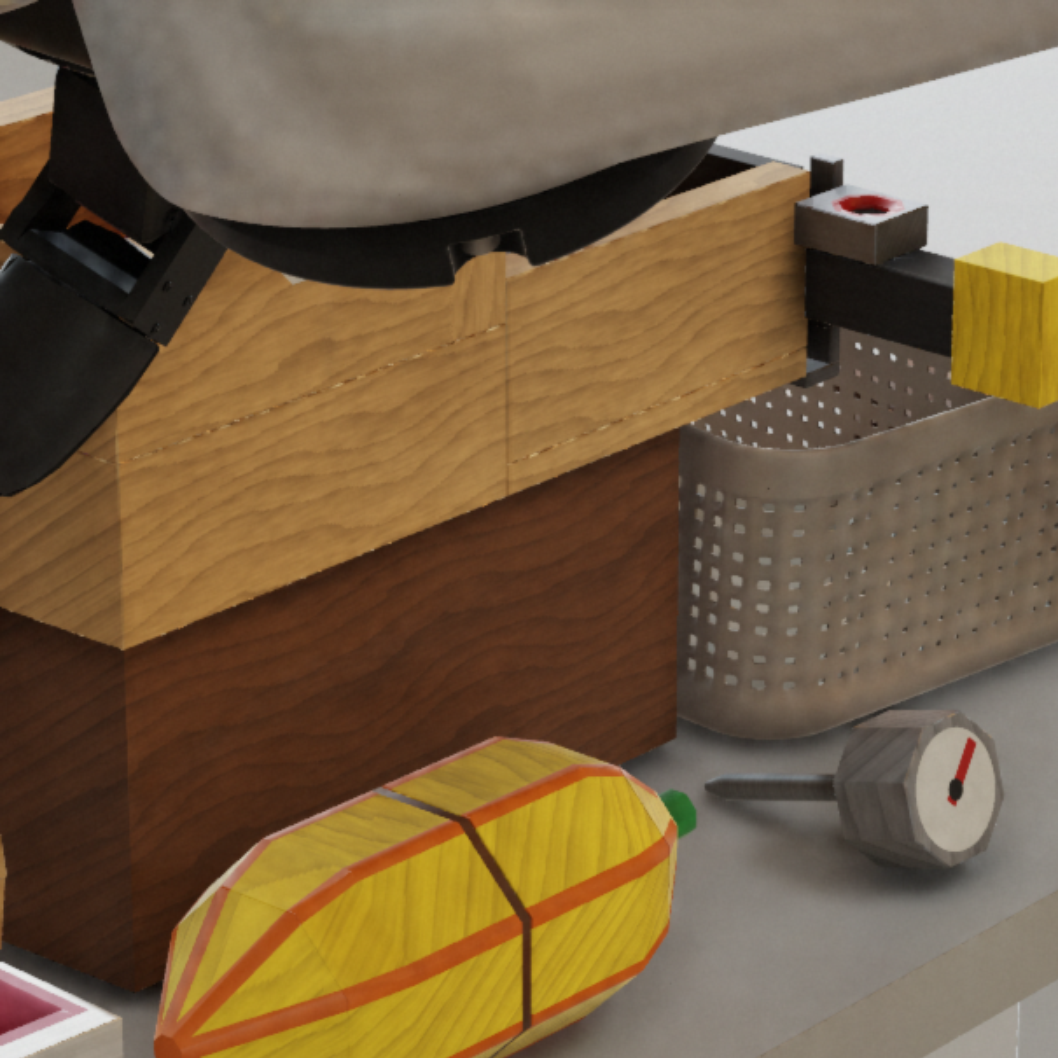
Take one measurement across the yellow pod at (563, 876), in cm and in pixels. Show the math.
Real size ≈ 4.5 cm
Edges: (521, 740), (602, 1001)
Size in the image = √((602 − 521)² + (1001 − 740)²) = 273 px
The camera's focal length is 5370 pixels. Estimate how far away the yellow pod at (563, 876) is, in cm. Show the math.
Depth = focal length × real size ÷ size in the image = 5370 × 4.5 ÷ 273 = 88.5 cm
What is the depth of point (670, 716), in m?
0.996
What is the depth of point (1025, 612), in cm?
104.3
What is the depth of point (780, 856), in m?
0.959
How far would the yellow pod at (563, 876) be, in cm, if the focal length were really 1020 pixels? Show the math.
Depth = focal length × real size ÷ size in the image = 1020 × 4.5 ÷ 273 = 16.8 cm
